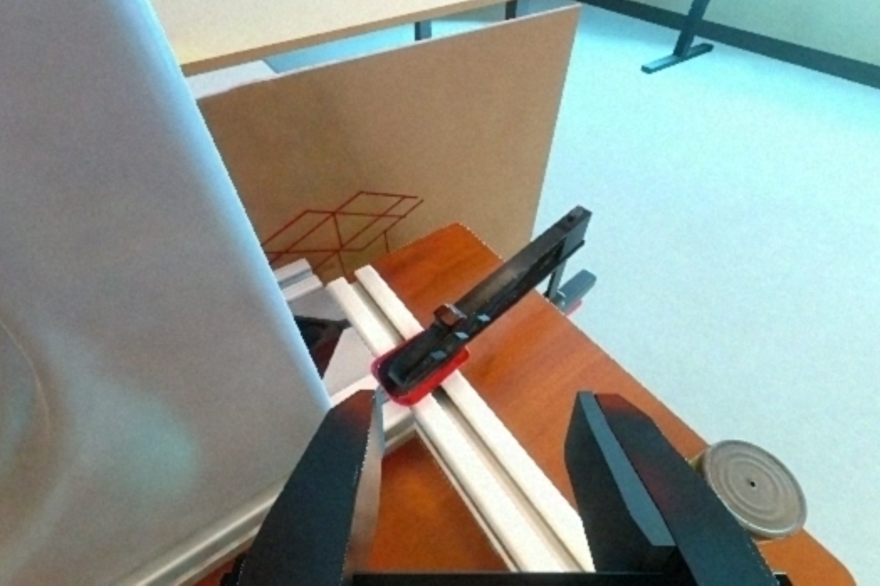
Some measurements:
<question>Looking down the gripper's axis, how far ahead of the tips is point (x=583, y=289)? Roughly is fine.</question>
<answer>Roughly 0.28 metres ahead of the tips.</answer>
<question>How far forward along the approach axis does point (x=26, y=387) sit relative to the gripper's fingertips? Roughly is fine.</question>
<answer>That'd be 0.02 metres.</answer>
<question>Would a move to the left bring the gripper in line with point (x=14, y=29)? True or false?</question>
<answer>true</answer>
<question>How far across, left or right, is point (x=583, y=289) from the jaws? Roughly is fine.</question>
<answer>0.14 metres right, approximately.</answer>
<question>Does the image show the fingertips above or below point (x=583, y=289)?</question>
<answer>The fingertips appear below point (x=583, y=289) in the image.</answer>
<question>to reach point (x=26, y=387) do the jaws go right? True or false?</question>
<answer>false</answer>
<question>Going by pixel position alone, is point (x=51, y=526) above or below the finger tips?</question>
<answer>Point (x=51, y=526) appears below the finger tips in the picture.</answer>
